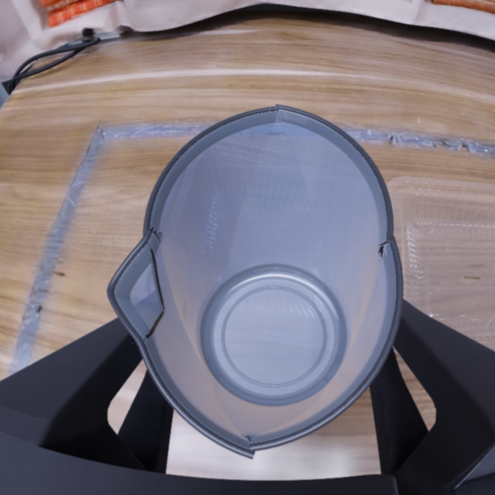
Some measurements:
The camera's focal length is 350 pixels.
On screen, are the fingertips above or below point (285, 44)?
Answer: Below
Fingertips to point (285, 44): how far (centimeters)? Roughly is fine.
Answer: Approximately 39 cm
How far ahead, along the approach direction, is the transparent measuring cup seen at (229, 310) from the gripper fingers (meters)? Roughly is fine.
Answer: Approximately 0.03 m
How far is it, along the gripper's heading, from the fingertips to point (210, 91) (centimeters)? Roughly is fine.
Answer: Approximately 30 cm
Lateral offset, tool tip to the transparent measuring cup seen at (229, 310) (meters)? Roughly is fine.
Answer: Left: 0.02 m
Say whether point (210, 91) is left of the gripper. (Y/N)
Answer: Y
